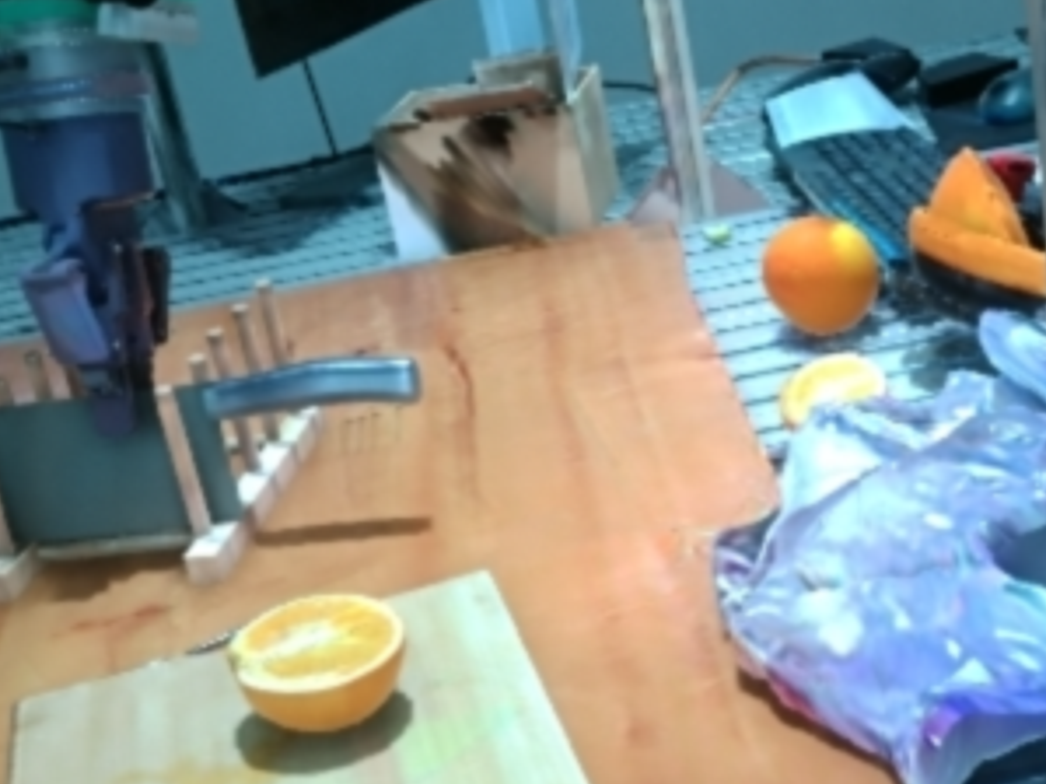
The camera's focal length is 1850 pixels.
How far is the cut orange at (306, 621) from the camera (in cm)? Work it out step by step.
True size ≈ 6.9 cm
Edges: (224, 651), (371, 598)
Size in the image = √((371 − 224)² + (651 − 598)²) = 156 px
Depth = focal length × true size / size in the image = 1850 × 6.9 / 156 = 81.8 cm
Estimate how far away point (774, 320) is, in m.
1.282
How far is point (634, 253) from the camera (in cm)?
144.1
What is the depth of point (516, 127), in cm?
147.7
